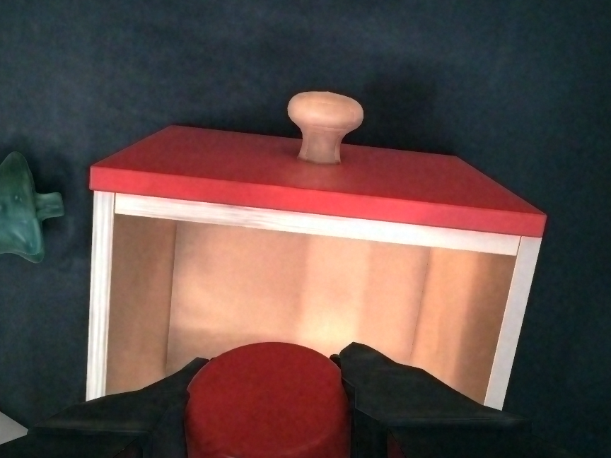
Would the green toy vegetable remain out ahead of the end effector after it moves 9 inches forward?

no

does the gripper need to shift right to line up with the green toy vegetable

no

